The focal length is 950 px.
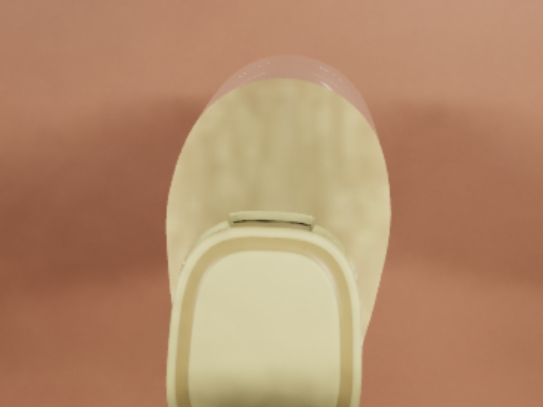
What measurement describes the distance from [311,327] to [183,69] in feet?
0.773

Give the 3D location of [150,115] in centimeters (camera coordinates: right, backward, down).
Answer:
(-5.2, -41.3, -3.8)

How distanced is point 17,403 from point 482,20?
0.899ft

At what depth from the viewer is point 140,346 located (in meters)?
0.441

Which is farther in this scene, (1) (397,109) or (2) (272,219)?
(1) (397,109)

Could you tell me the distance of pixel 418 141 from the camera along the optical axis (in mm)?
411

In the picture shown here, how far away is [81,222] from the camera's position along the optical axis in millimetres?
427

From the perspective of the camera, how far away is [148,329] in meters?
0.438

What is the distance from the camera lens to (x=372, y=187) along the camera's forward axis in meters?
0.254

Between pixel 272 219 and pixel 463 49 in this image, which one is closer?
pixel 272 219

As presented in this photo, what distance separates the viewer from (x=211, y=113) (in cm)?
30.5

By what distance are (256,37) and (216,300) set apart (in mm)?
230

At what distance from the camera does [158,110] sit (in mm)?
413

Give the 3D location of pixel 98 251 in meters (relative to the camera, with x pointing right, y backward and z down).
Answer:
(-0.077, -0.430, 0.022)

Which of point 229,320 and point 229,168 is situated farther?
point 229,168

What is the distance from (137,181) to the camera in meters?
0.421

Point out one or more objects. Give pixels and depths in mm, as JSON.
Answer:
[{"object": "green bottle", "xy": [295, 183], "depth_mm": 217}]

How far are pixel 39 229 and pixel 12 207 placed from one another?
0.049 ft
